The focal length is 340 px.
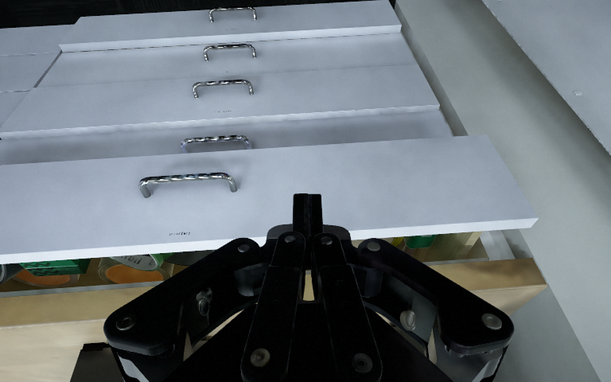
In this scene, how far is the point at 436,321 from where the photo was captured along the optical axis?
117 mm

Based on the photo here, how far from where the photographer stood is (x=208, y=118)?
588mm

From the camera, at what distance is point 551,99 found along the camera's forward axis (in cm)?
60.0

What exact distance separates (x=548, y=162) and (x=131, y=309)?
58.1 centimetres

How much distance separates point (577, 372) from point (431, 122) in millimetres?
385

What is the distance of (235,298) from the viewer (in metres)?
0.142

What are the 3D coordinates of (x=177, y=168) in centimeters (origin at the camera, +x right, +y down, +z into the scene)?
(-16.2, -2.9, 42.8)

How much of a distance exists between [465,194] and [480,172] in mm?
45

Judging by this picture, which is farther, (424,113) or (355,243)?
(424,113)

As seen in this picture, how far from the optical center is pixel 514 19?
68.6cm

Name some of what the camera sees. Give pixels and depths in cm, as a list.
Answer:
- green carton (35, 271): 45.2 cm

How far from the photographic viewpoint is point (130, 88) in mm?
655

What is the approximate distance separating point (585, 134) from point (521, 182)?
17.2 cm

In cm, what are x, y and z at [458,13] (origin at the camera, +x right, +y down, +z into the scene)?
(36.6, -42.3, 81.2)

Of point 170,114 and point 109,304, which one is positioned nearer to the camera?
point 109,304

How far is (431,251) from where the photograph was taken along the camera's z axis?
567mm

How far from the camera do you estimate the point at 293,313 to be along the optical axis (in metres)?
0.105
